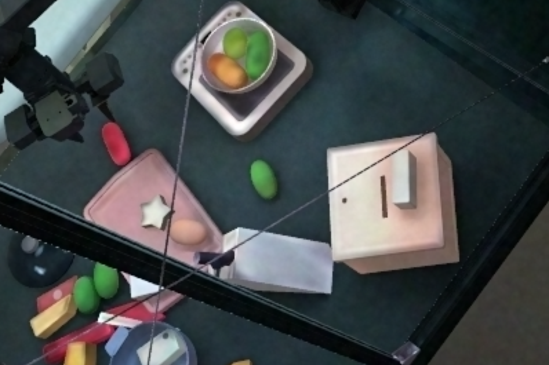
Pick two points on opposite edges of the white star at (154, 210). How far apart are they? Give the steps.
Real span ~ 4.9 cm
Edges: (152, 226), (157, 194)
Apparent span = sqrt((157 - 152)**2 + (226 - 194)**2) = 32 px
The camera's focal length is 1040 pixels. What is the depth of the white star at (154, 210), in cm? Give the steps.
Depth = focal length * real span / apparent span = 1040 * 4.9 / 32 = 159.2 cm
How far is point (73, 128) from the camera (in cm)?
144.4
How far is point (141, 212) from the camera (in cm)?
156.2
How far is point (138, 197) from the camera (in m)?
1.573
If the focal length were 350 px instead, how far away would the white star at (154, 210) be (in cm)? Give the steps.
Depth = focal length * real span / apparent span = 350 * 4.9 / 32 = 53.6 cm
